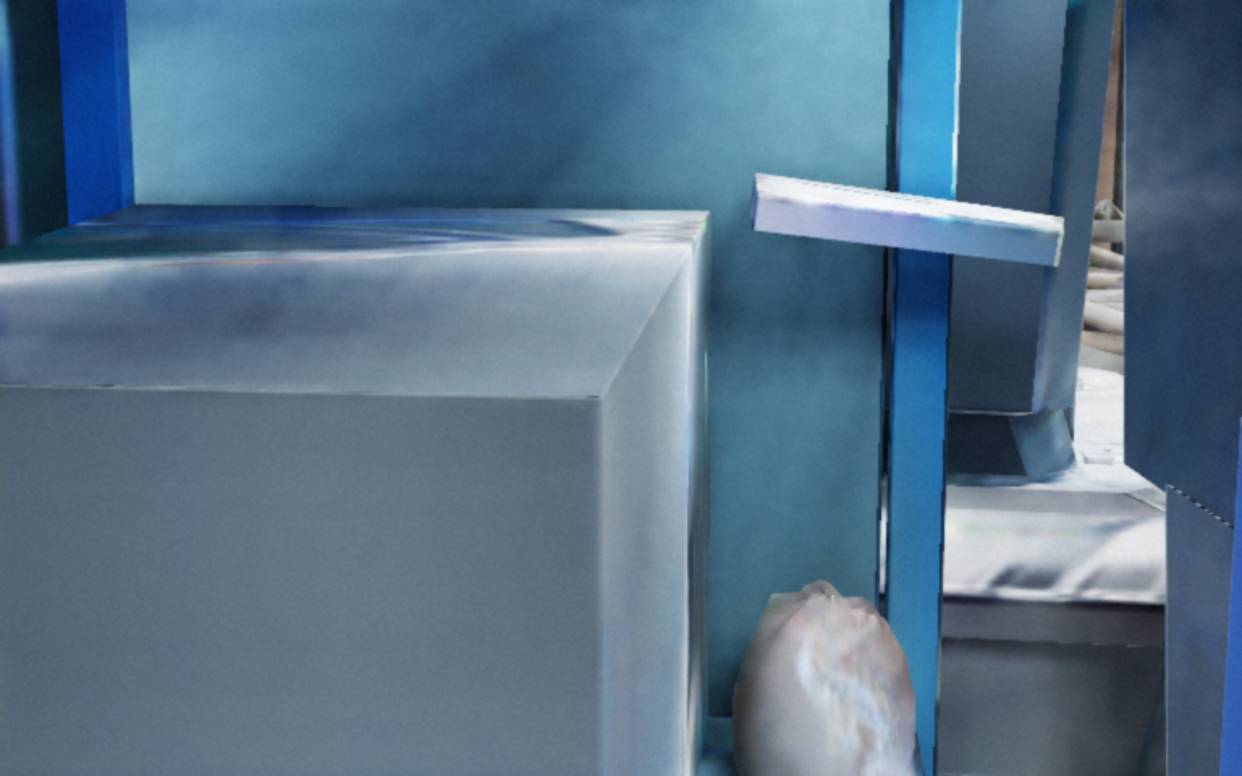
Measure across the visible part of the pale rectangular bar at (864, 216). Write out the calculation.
True size ≈ 13.0 cm
Edges: (750, 200), (1062, 245)
Apparent size = √((1062 - 750)² + (245 - 200)²) = 315 px
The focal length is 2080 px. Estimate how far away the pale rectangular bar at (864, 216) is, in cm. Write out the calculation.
Depth = focal length × true size / apparent size = 2080 × 13.0 / 315 = 85.8 cm
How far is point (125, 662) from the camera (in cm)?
54.1
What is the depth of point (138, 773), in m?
0.547
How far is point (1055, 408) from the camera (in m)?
0.981
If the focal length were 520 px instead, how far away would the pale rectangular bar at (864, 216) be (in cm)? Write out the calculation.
Depth = focal length × true size / apparent size = 520 × 13.0 / 315 = 21.5 cm
